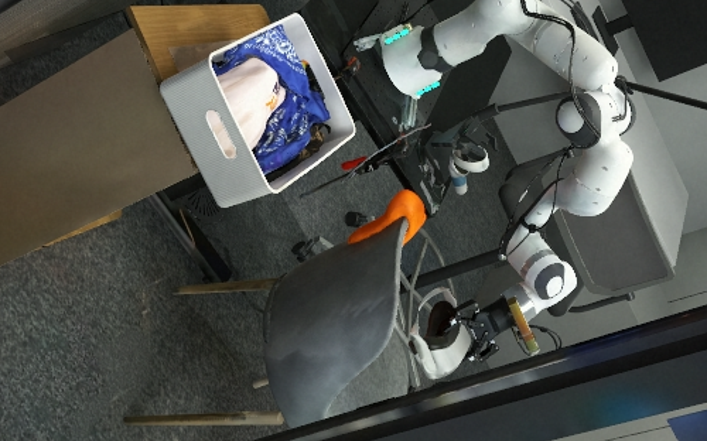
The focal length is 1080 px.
The real-world distance between the hand controller at (463,168) and the white plastic storage bin at (229,174) is approximately 0.77 m.
Measured from the camera, the closer of the orange cloth at (399,208) and the white plastic storage bin at (229,174) is the white plastic storage bin.
From where the picture was taken, the hand controller at (463,168) is about 2.66 m away.
The camera's distance to the clamp at (383,159) comes out to 2.57 m.
